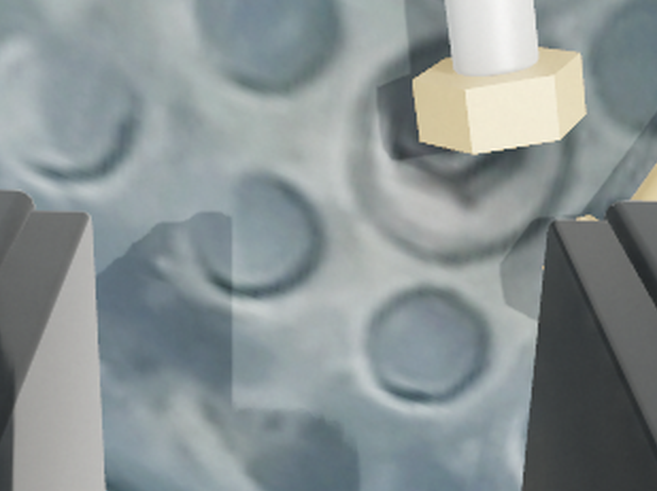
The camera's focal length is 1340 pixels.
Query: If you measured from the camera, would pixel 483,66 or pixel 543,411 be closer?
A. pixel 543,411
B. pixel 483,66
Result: A.
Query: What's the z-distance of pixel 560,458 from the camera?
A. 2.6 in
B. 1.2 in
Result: A.
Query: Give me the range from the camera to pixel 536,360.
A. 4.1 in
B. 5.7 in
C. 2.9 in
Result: C.
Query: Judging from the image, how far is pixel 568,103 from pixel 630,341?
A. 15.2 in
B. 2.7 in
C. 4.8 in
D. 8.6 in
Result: B.
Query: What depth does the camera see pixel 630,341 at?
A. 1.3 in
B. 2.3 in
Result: B.
